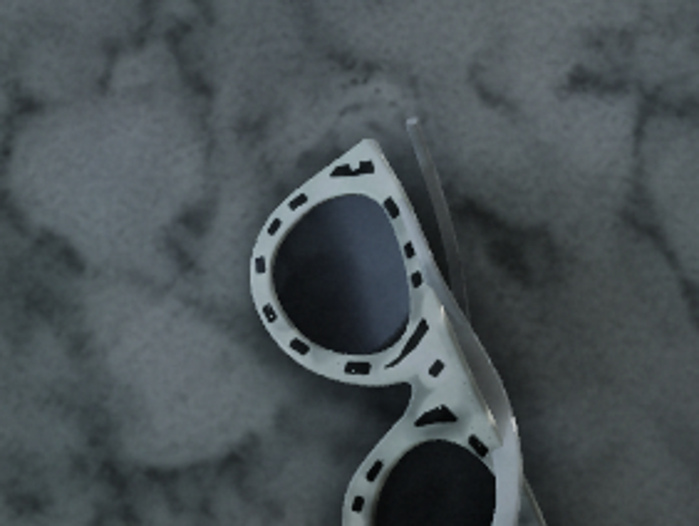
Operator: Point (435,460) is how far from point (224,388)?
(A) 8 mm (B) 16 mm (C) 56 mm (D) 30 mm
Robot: C
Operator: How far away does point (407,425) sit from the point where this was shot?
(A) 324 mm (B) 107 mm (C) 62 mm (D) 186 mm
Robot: A
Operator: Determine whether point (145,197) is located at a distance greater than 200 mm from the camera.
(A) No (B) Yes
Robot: B
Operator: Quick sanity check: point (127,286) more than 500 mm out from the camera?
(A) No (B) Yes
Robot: A
